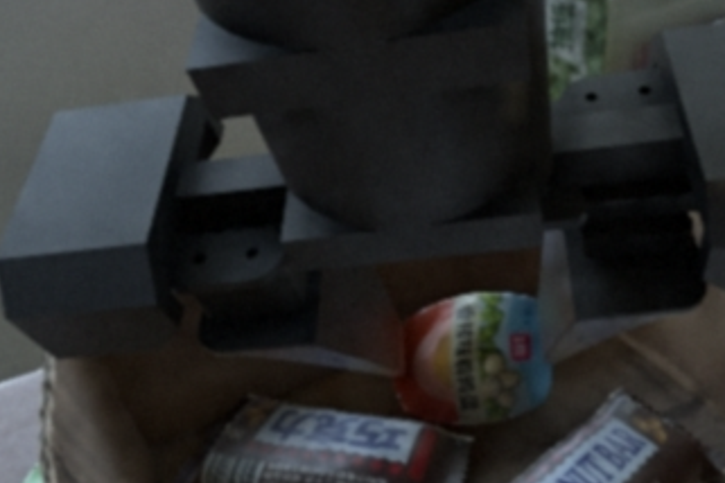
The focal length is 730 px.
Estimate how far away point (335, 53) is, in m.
0.10
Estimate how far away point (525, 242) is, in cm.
13.7
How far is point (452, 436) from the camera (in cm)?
21.8
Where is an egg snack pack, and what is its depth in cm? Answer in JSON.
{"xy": [495, 380], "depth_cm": 21.8}
